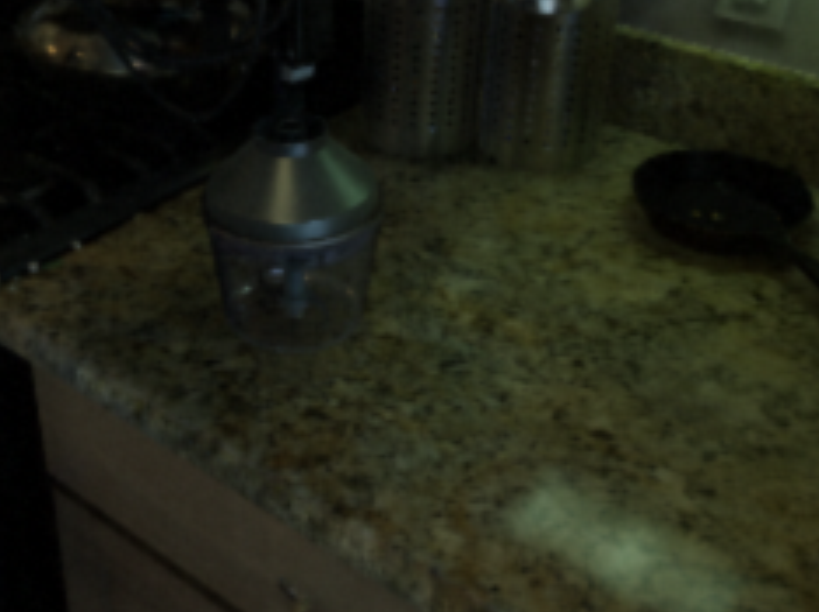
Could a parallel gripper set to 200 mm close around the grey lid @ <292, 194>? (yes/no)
Yes.
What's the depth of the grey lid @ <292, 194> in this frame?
It's roughly 816 mm from the lens.
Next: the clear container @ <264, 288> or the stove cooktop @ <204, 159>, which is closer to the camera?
The clear container, I think.
